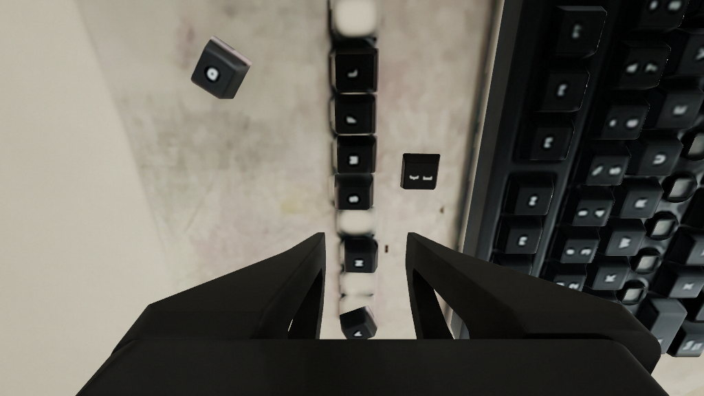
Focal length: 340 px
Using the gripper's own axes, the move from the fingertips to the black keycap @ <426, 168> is 28 mm to the right, 19 mm up and 35 mm forward.
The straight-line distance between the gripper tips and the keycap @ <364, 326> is 80 mm.
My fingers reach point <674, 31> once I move 109 mm to the right, 73 mm up and 26 mm forward.
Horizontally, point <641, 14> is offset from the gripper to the right.
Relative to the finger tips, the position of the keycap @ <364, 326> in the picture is lower.
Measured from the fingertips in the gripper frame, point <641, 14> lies 91 mm to the right, 78 mm up and 20 mm forward.
